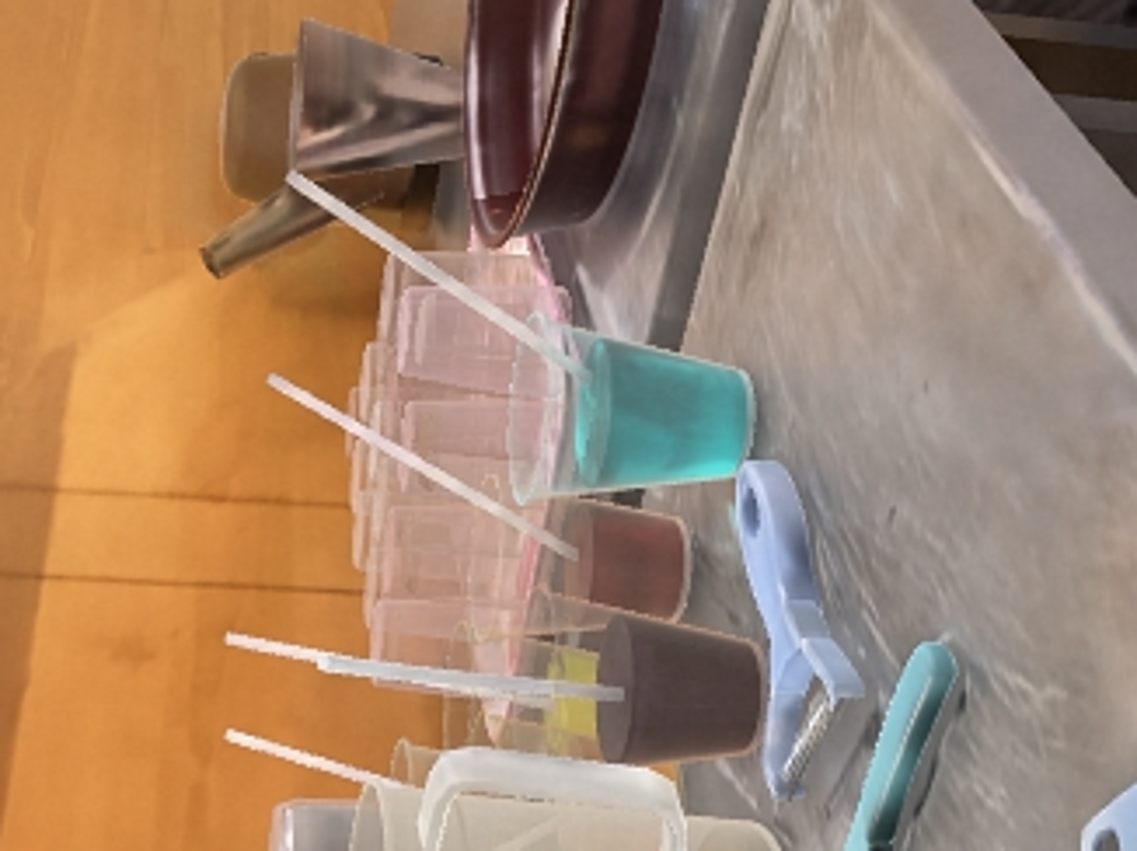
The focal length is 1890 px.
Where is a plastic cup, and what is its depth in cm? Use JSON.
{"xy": [685, 406], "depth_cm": 71.0}
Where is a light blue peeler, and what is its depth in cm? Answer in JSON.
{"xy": [765, 528], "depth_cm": 65.4}
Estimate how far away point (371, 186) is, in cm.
155.1
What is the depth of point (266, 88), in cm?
157.1
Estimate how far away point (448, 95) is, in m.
1.311
